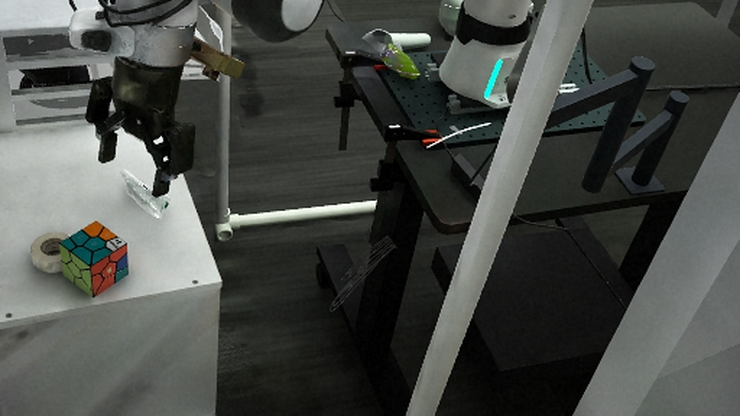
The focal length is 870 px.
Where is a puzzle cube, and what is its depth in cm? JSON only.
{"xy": [94, 269], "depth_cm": 104.9}
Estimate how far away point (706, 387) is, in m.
0.393
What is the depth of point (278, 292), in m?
2.203
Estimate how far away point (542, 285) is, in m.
2.121
